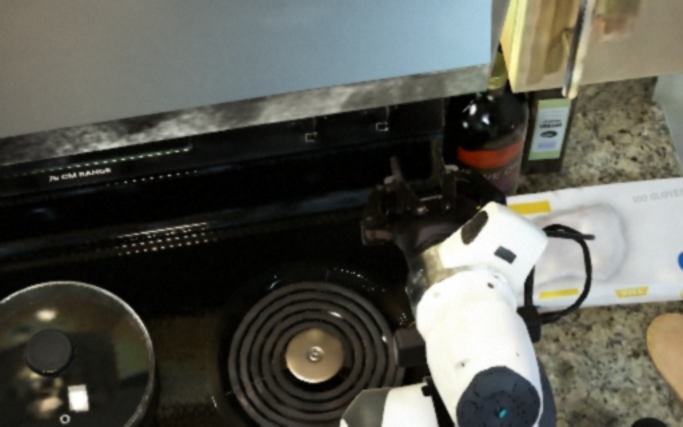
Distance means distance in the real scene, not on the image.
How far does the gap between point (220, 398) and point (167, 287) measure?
0.14m

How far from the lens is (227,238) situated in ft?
6.30

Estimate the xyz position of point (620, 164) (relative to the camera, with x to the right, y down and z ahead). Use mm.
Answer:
(323, -56, 2020)

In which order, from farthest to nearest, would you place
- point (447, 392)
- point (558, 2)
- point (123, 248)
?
point (123, 248)
point (447, 392)
point (558, 2)

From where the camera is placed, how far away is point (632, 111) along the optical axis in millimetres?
2053

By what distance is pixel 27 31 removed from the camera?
1.06 meters

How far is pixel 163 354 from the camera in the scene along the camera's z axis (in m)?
1.86

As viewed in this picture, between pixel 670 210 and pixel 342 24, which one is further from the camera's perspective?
pixel 670 210

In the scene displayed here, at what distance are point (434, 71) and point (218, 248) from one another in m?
0.85

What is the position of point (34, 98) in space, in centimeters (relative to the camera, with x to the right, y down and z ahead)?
(-18.8, -7.1, 107.0)

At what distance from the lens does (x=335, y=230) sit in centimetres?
192.4

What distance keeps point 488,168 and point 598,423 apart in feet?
0.98

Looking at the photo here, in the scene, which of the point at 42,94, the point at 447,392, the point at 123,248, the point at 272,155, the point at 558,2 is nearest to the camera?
the point at 42,94

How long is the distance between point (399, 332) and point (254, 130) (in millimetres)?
300

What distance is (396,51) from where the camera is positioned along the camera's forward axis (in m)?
1.09

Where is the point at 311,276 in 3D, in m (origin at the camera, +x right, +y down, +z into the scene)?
(-0.033, 0.069, 1.903)

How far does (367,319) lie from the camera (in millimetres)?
1861

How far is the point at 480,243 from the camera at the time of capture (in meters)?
1.48

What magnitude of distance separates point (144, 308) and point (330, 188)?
0.24m

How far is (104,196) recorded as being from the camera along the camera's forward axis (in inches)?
73.29

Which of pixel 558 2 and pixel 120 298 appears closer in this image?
pixel 558 2

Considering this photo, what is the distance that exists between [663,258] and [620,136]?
0.19 meters

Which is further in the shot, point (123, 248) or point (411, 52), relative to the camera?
point (123, 248)
